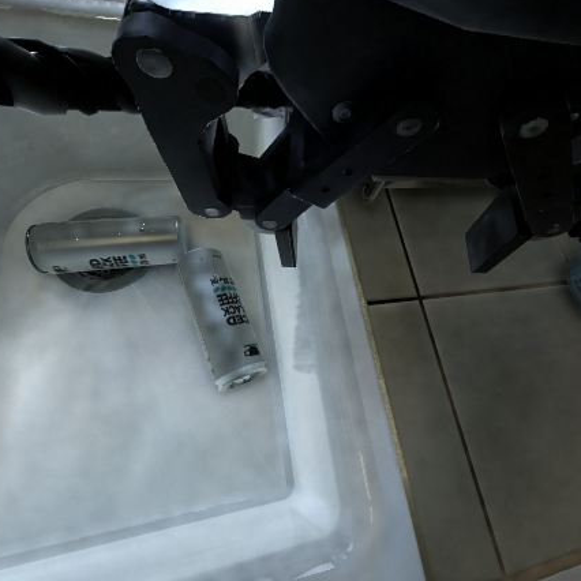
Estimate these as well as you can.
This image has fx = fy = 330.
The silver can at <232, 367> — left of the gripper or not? Yep
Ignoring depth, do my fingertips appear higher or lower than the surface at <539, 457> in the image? Higher
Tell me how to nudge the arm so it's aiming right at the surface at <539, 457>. Right by 0.119 meters, then down by 0.101 meters
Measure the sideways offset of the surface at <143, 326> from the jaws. Left by 0.227 meters
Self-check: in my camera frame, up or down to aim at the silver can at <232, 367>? Down
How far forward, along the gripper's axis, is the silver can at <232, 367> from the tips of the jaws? 0.190 meters
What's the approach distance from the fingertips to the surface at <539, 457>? 0.092 meters
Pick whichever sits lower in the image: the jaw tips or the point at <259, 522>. The point at <259, 522>
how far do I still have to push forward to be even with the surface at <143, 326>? 0.231 meters
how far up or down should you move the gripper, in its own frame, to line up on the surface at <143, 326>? Up by 0.021 meters
